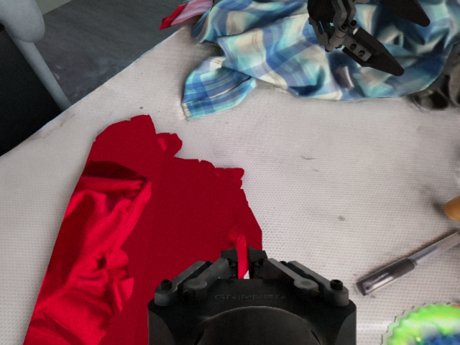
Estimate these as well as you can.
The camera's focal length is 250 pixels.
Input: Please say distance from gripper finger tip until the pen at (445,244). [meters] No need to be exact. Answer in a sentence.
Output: From the fingertips, the distance to the pen at (445,244) comes to 0.22 m.
